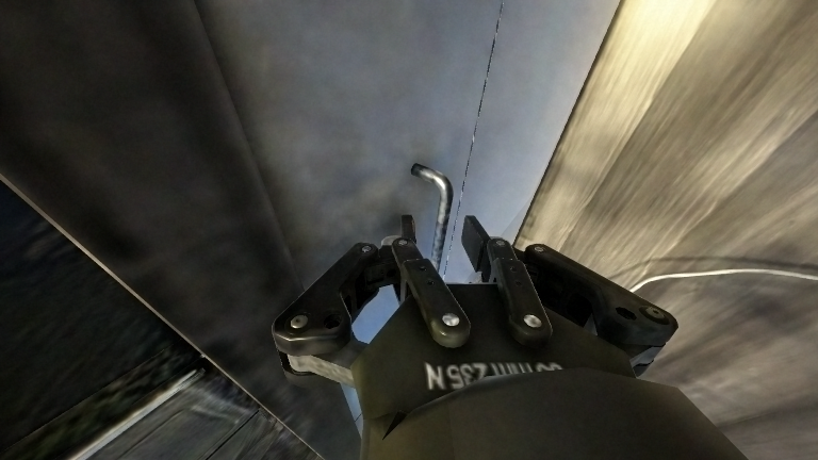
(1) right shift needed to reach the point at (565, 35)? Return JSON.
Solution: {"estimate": true}
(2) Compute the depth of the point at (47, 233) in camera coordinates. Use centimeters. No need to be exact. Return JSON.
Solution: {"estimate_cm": 24}
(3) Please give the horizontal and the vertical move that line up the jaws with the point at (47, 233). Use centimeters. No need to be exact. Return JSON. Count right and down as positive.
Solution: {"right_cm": -38, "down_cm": 4}
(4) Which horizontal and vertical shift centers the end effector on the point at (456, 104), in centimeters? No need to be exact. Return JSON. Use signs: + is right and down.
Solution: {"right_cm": 1, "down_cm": -8}
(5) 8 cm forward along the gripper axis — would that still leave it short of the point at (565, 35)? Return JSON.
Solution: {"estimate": true}
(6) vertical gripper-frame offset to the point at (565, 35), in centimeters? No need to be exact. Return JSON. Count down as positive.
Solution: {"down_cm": -15}
